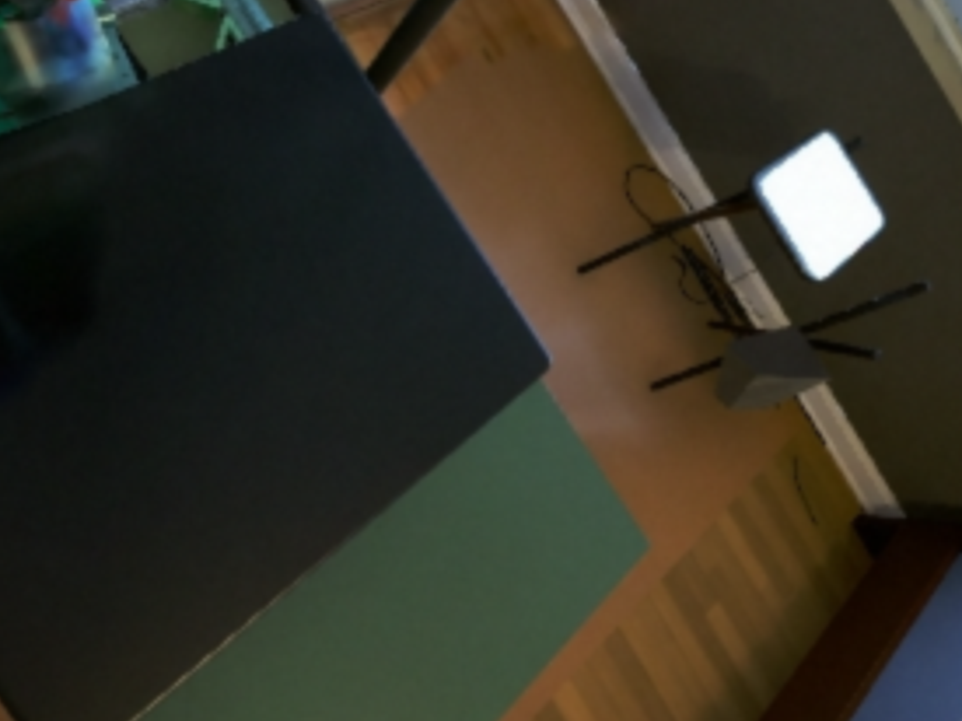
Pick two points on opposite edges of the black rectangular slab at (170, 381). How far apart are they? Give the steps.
Actual size ≈ 43.5 cm
Edge pixels: (5, 133), (302, 580)
Size in the image = √((302 − 5)² + (580 − 133)²) = 537 px
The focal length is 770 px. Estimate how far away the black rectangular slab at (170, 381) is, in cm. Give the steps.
Depth = focal length × actual size ÷ size in the image = 770 × 43.5 ÷ 537 = 62.4 cm
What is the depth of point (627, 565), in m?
0.959
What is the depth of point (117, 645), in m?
0.569
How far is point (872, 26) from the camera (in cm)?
165.5
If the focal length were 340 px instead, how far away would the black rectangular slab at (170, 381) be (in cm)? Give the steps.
Depth = focal length × actual size ÷ size in the image = 340 × 43.5 ÷ 537 = 27.5 cm
